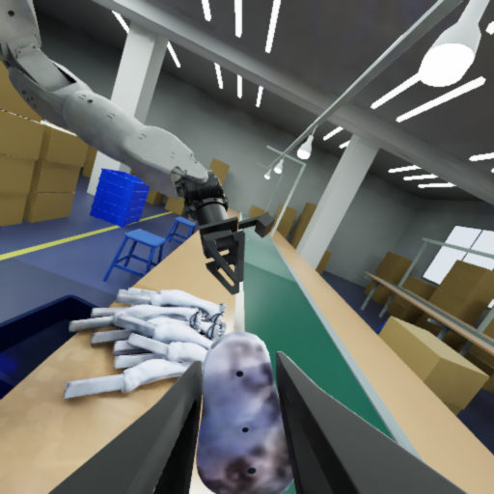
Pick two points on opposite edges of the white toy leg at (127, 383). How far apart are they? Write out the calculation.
Actual size ≈ 3.6 cm
Opposite edges: (124, 371), (130, 391)
Apparent size = √((130 - 124)² + (391 - 371)²) = 21 px
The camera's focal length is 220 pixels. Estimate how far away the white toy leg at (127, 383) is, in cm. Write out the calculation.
Depth = focal length · actual size / apparent size = 220 · 3.6 / 21 = 37.7 cm
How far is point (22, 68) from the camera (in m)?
0.44
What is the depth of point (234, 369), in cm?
9.0
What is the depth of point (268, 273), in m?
1.51
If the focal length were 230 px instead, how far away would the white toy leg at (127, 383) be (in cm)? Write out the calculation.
Depth = focal length · actual size / apparent size = 230 · 3.6 / 21 = 39.4 cm
